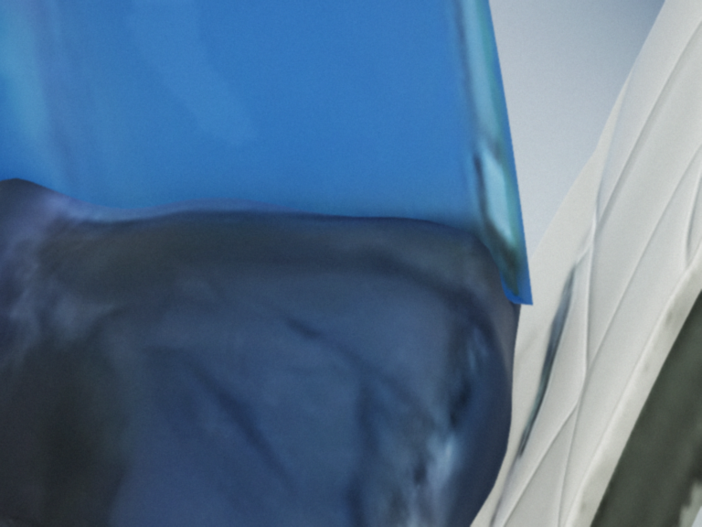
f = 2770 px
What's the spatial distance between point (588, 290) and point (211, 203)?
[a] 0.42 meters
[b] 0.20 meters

[b]

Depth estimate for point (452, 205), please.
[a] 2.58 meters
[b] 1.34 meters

[b]

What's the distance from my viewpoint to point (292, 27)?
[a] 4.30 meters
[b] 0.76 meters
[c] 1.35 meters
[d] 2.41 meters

[c]

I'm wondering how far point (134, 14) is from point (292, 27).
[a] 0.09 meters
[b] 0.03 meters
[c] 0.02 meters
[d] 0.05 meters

[a]

